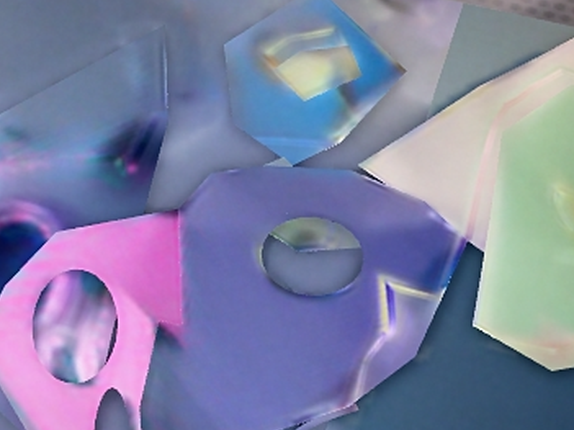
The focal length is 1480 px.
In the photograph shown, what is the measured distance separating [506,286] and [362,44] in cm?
17.6

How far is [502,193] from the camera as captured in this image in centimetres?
84.1

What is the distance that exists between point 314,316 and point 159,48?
0.640 feet

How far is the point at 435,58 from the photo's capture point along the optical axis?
0.886 m

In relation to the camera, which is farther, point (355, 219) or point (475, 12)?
point (475, 12)

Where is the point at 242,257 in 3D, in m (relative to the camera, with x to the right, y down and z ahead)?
(-0.024, 0.024, 0.820)

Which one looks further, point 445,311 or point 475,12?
point 475,12

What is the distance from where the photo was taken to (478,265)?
32.50 inches

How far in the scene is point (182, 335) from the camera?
2.626 feet

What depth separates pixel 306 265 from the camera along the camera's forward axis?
32.44 inches

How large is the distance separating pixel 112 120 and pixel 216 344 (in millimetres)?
153

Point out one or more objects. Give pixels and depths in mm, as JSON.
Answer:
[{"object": "purple paper sheet", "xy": [275, 378], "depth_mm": 790}, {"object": "blue paper sheet", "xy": [285, 82], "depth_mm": 874}, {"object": "translucent sheet", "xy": [71, 156], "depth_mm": 849}, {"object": "pink paper sheet", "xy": [67, 417], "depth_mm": 776}]

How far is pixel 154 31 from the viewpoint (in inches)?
34.96

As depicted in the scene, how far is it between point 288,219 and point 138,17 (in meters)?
0.165

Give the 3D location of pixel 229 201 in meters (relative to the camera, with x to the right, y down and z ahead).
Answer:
(-0.032, -0.007, 0.835)

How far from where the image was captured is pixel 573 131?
2.820ft

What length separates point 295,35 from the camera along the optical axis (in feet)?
2.916
